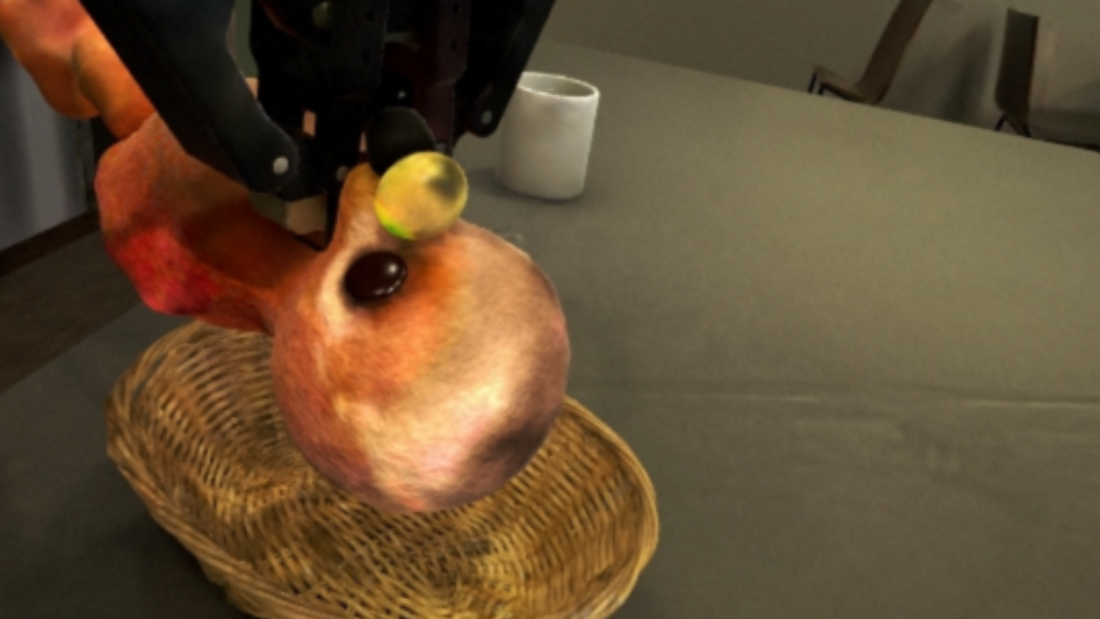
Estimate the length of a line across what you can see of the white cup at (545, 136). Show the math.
Actual size: about 7.9 cm
Endpoints: (502, 129), (589, 144)
Size in the image = sqrt((589 - 502)^2 + (144 - 129)^2) = 88 px
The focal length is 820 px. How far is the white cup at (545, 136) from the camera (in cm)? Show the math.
Depth = focal length * actual size / size in the image = 820 * 7.9 / 88 = 73.6 cm
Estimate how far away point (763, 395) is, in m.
0.49
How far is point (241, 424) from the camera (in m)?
0.36
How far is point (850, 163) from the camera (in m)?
1.04
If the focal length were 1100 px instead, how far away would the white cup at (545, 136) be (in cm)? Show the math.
Depth = focal length * actual size / size in the image = 1100 * 7.9 / 88 = 98.8 cm
